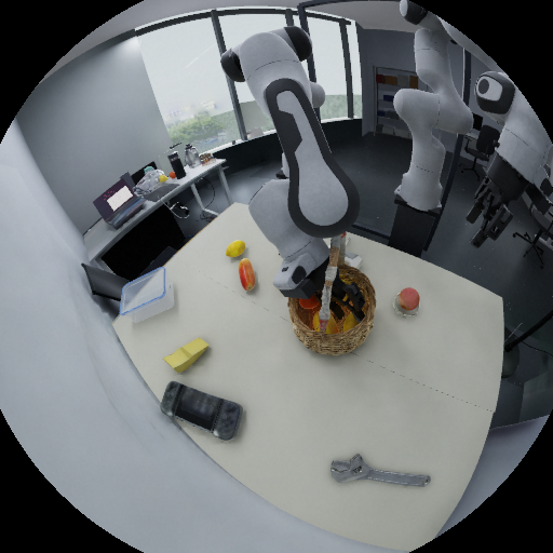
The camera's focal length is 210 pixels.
farther item, the pink peach @ column 407, row 302 vs the clear plastic box @ column 148, row 312 ... The clear plastic box
camera range to the point at column 376, row 359 ... 436 millimeters
real distance the silver adjustable wrench @ column 368, row 470 to the red yellow mango @ column 246, row 273 ... 592 millimeters
depth of the silver adjustable wrench @ column 368, row 470 ... 270 millimeters
the point at column 371, row 366 rearward offset from the point at column 326, row 165 ... 188 millimeters
